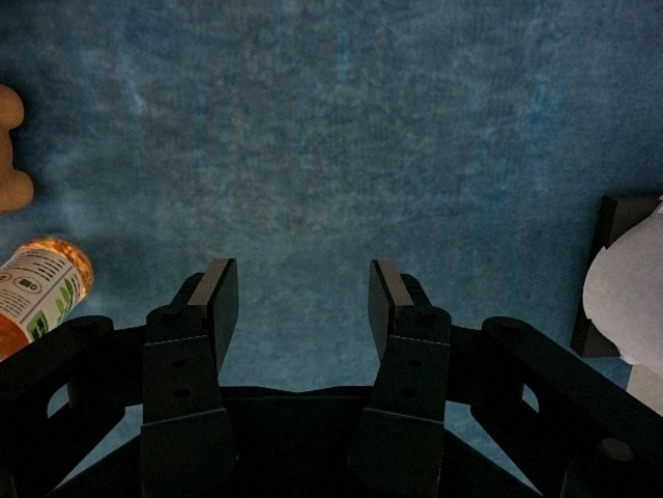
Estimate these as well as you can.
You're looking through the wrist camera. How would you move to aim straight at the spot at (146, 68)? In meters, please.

0.129 left, 0.071 up

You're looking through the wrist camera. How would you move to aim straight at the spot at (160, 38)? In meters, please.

0.116 left, 0.094 up

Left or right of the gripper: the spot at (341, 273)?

right

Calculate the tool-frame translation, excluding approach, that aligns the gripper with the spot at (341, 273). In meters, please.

0.030 right, 0.115 down

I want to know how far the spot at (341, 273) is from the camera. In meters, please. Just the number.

0.472

